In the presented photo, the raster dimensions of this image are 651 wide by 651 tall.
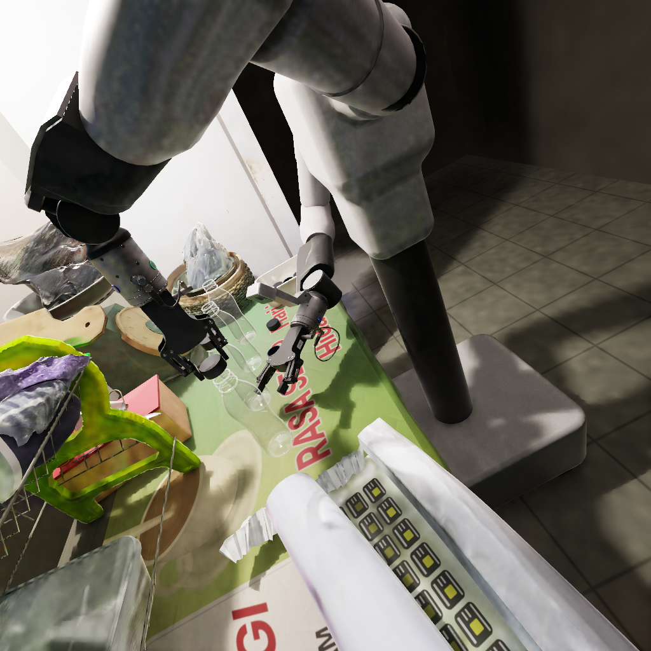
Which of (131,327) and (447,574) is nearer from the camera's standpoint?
(447,574)

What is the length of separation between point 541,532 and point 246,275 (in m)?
1.183

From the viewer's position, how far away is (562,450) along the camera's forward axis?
0.980m

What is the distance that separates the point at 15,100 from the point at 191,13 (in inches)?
48.51

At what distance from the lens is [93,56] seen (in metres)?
0.224

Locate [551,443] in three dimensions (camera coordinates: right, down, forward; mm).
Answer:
(605, 316, 950)

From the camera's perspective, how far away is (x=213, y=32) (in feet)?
0.627

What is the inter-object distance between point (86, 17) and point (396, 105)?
319mm

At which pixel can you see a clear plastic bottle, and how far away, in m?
(236, 404), 0.586 m

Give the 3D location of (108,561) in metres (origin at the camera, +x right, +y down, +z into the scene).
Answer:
(-0.285, 0.309, 0.466)

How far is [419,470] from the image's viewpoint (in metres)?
0.464

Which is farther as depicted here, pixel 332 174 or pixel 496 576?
pixel 332 174

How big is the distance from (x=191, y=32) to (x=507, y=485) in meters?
1.168

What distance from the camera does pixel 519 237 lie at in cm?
208.8

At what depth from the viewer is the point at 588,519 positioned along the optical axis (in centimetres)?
99.4

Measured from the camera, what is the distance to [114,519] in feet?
2.415

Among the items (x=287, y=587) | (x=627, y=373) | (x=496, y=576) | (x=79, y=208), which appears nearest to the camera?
(x=496, y=576)

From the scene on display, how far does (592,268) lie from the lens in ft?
5.496

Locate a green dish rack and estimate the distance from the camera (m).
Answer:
[84, 506], 0.728 m
